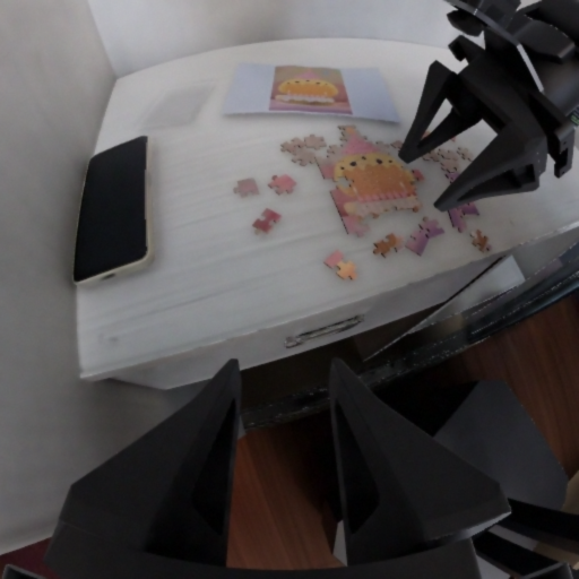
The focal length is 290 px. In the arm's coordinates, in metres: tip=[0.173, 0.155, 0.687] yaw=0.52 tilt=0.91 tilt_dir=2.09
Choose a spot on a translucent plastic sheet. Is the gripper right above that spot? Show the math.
Translucent plastic sheet: pixel (183, 98)
Where the gripper would land: (285, 400)
Gap right in the image ≈ -0.133 m
Gap up in the image ≈ 0.333 m
Image right, in the arm's axes = (cos(yaw), sin(yaw)) = (cos(0.52), sin(0.52)) = (0.868, 0.497)
Image up, in the arm's axes = (-sin(yaw), cos(yaw)) = (-0.497, 0.868)
Move = gap right × image right + gap up × image up = -0.133 × (0.868, 0.497) + 0.333 × (-0.497, 0.868) = (-0.281, 0.223) m
Target = tip + move = (0.173, 0.155) + (-0.281, 0.223) = (-0.108, 0.378) m
Distance to move = √((-0.281)² + 0.223²) = 0.359 m
Lined up (within 0.02 m)? 0.359 ≥ 0.02, so no
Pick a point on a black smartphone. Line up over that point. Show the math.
Black smartphone: pixel (113, 191)
Where the gripper would land: (285, 400)
Gap right in the image ≈ -0.161 m
Gap up in the image ≈ 0.159 m
Image right, in the arm's axes = (cos(yaw), sin(yaw)) = (cos(0.52), sin(0.52)) = (0.868, 0.497)
Image up, in the arm's axes = (-sin(yaw), cos(yaw)) = (-0.497, 0.868)
Move = gap right × image right + gap up × image up = -0.161 × (0.868, 0.497) + 0.159 × (-0.497, 0.868) = (-0.219, 0.058) m
Target = tip + move = (0.173, 0.155) + (-0.219, 0.058) = (-0.046, 0.213) m
Distance to move = √((-0.219)² + 0.058²) = 0.227 m
Lined up before the move (within 0.02 m)? 0.227 ≥ 0.02, so no
